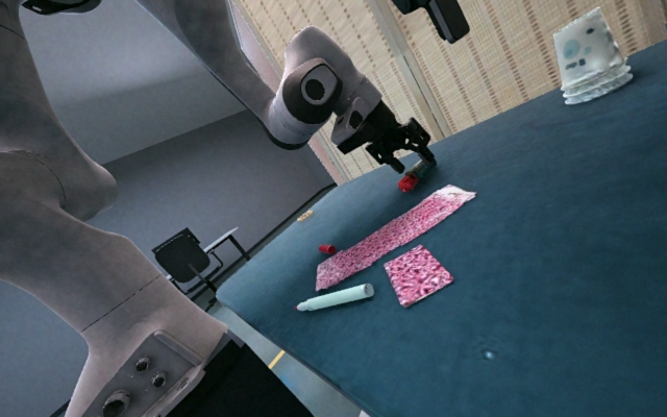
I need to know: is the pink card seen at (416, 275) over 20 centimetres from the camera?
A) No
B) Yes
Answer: B
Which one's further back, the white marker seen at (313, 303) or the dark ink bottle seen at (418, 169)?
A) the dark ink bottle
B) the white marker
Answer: A
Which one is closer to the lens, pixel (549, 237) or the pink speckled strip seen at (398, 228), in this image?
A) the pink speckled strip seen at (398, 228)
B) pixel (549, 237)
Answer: B
